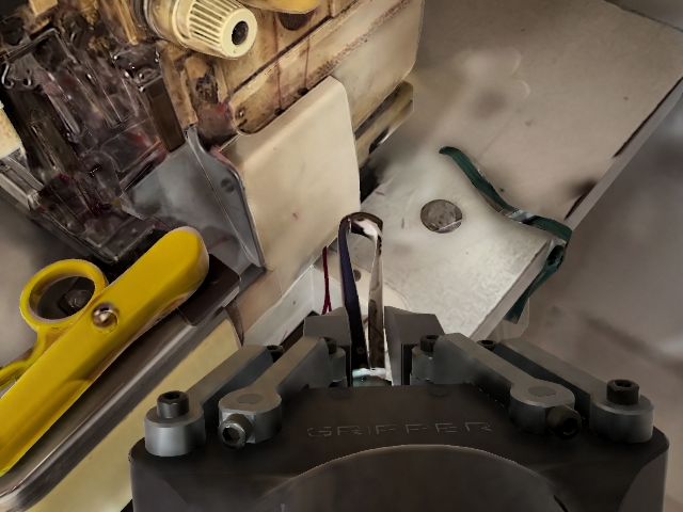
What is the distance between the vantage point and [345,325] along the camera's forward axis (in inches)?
7.43

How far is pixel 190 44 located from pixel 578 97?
0.951 ft

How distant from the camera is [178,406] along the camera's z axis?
0.115 meters

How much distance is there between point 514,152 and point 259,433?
12.37 inches

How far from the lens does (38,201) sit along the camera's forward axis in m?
0.233

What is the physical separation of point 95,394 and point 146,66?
105 millimetres

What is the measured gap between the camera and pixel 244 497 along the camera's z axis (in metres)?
0.103

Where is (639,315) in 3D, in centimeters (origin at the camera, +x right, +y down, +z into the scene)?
(31.8, 6.3, 73.3)

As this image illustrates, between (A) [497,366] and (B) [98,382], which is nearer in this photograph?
(A) [497,366]

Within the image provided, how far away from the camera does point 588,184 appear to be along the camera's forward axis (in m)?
0.381

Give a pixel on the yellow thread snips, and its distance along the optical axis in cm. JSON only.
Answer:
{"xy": [67, 349], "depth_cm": 20.7}

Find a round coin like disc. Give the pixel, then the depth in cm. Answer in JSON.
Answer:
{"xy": [435, 211], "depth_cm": 36.6}

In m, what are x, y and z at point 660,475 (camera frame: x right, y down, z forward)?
(0.053, 0.036, 0.114)

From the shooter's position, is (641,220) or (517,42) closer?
(517,42)

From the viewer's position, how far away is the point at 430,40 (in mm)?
458

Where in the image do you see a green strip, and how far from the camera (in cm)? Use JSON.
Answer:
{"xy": [517, 307], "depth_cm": 43.0}

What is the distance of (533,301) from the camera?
84.1 cm

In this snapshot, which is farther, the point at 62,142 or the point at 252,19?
the point at 62,142

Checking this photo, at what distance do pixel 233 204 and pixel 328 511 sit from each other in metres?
0.214

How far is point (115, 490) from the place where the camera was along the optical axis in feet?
0.810
